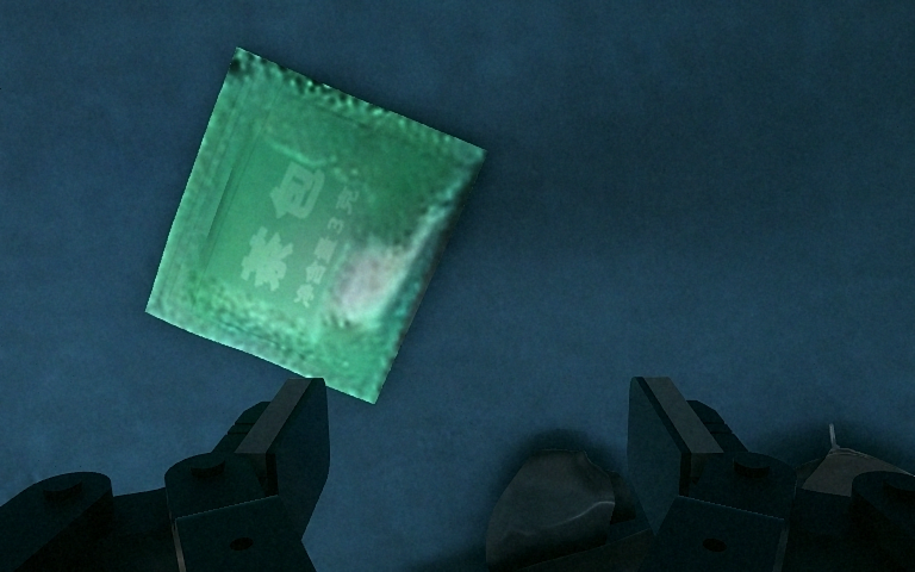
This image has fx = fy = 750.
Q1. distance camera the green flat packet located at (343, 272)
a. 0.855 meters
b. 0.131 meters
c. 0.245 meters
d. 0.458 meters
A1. c

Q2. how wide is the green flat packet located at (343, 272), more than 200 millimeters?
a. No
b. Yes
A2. a

